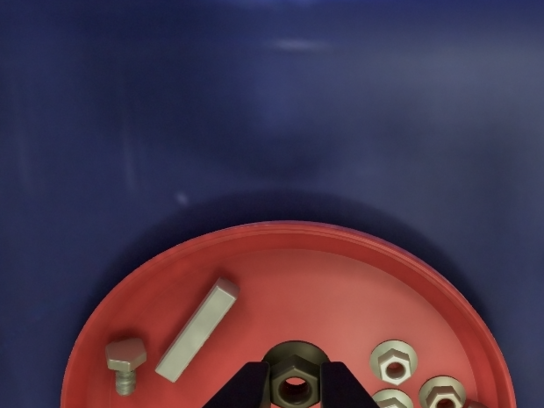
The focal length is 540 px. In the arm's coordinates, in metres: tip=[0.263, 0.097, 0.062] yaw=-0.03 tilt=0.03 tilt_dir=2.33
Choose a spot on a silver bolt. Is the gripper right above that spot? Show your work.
Silver bolt: pixel (125, 354)
Spot straight below the gripper: (303, 269)
Gap right in the image ~ -0.049 m
Gap up in the image ~ -0.022 m
Image right, in the arm's axes = (cos(yaw), sin(yaw)) = (cos(-0.03), sin(-0.03)) = (1.000, -0.030)
Image up, in the arm's axes = (-sin(yaw), cos(yaw)) = (0.030, 1.000)
Move = gap right * image right + gap up * image up = -0.049 * (1.000, -0.030) + (-0.022) * (0.030, 1.000) = (-0.050, -0.021) m
Goal = tip + move = (0.263, 0.097) + (-0.050, -0.021) = (0.213, 0.076) m
Distance to move = sqrt((-0.050)**2 + (-0.021)**2) = 0.054 m
Lined up (within 0.02 m)? 0.054 >= 0.02, so no
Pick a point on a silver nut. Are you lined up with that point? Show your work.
Silver nut: pixel (435, 390)
Spot straight below the gripper: (303, 269)
Gap right in the image ~ 0.038 m
Gap up in the image ~ -0.036 m
Image right, in the arm's axes = (cos(yaw), sin(yaw)) = (cos(-0.03), sin(-0.03)) = (1.000, -0.030)
Image up, in the arm's axes = (-sin(yaw), cos(yaw)) = (0.030, 1.000)
Move = gap right * image right + gap up * image up = 0.038 * (1.000, -0.030) + (-0.036) * (0.030, 1.000) = (0.037, -0.037) m
Goal = tip + move = (0.263, 0.097) + (0.037, -0.037) = (0.300, 0.060) m
Distance to move = sqrt(0.037**2 + (-0.037)**2) = 0.052 m
Lined up (within 0.02 m)? 0.052 >= 0.02, so no
